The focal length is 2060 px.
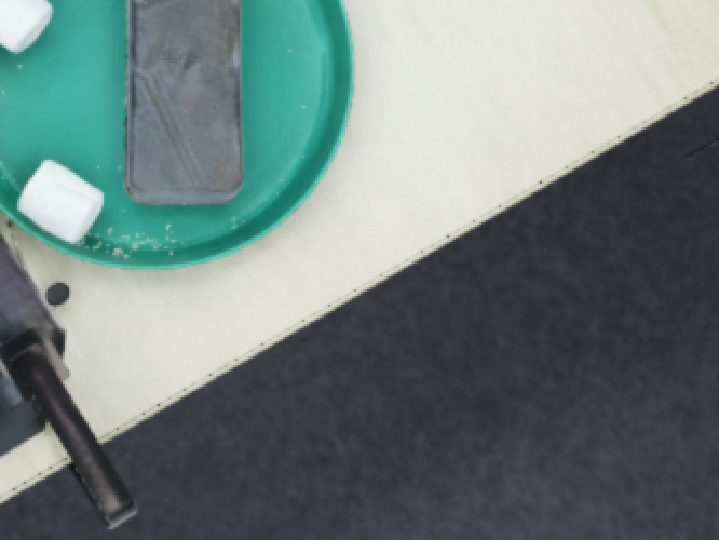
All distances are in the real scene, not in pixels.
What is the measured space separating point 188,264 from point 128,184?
1.82 inches

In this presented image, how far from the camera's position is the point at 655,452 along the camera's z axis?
1704 mm

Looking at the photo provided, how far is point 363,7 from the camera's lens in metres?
0.946

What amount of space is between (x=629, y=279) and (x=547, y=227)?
0.079 metres

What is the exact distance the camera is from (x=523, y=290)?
1.707m

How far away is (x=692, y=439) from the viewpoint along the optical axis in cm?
170.8

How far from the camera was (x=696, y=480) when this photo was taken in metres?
1.705

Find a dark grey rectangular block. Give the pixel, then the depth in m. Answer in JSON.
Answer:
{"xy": [201, 33], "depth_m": 0.901}

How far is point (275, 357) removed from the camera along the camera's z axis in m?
1.678

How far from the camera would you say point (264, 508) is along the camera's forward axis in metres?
1.664

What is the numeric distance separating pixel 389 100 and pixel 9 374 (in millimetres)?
213

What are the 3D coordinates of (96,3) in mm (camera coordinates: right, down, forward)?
(-120, -121, 927)

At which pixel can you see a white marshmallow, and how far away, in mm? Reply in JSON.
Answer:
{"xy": [16, 16], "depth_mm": 893}

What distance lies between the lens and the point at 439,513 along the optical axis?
167.9 centimetres

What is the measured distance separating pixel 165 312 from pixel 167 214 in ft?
0.143

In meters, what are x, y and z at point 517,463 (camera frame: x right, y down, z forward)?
(0.127, 0.156, 1.690)
